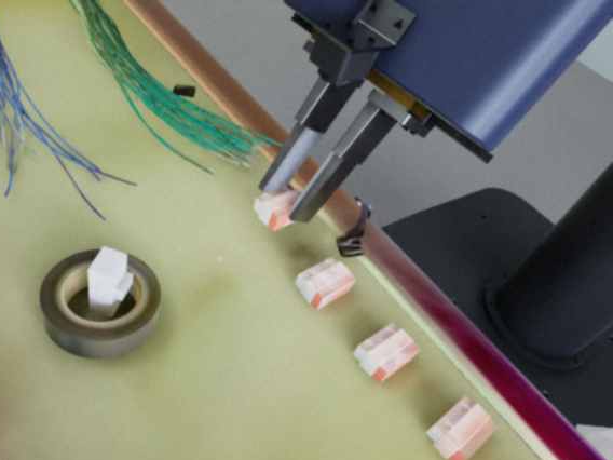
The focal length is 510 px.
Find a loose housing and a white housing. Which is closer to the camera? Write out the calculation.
Loose housing: at (273, 212), depth ≈ 31.4 cm
White housing: at (103, 279), depth ≈ 24.9 cm
Compare the depths: 24.9 < 31.4
Closer to the camera: white housing
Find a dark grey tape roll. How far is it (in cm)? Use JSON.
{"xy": [86, 335], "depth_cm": 24.3}
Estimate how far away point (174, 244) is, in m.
0.32
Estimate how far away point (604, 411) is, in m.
0.79
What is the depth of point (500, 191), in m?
1.14
